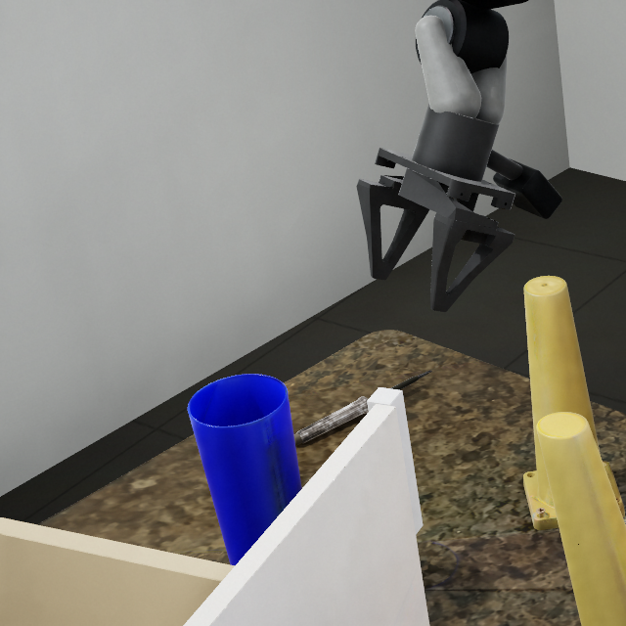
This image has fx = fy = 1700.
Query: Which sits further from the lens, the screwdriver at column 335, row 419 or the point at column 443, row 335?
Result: The point at column 443, row 335.
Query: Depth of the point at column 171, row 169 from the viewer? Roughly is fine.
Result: 3.1 metres.
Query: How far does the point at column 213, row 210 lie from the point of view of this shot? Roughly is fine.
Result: 3.2 metres.
